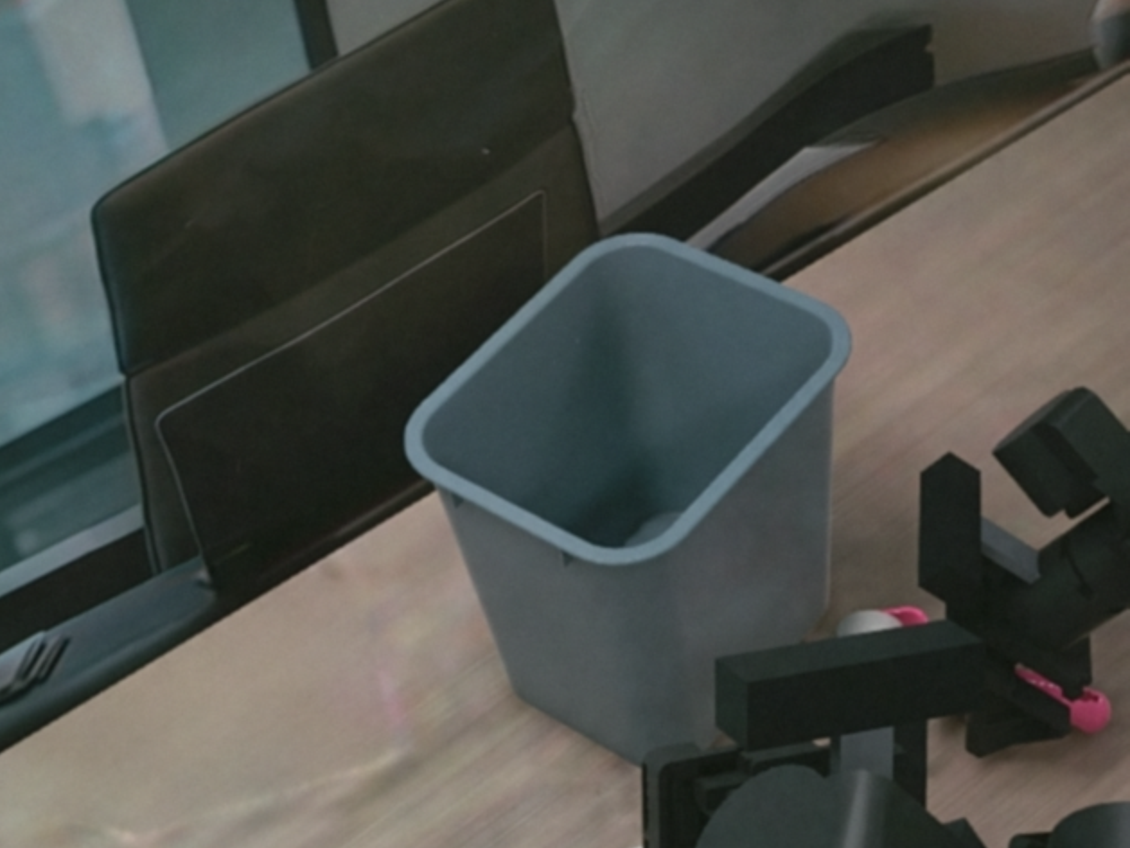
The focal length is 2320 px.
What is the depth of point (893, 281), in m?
1.759
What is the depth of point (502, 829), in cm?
147.8
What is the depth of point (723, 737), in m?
1.497
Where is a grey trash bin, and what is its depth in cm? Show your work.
Location: (647, 419)
Edge pixels: (497, 652), (808, 295)
Apparent size = √((808 - 497)² + (652 - 295)²) = 473 px
Physical size ≈ 30.1 cm
Distance = focal length × physical size / apparent size = 2320 × 30.1 / 473 = 147.6 cm
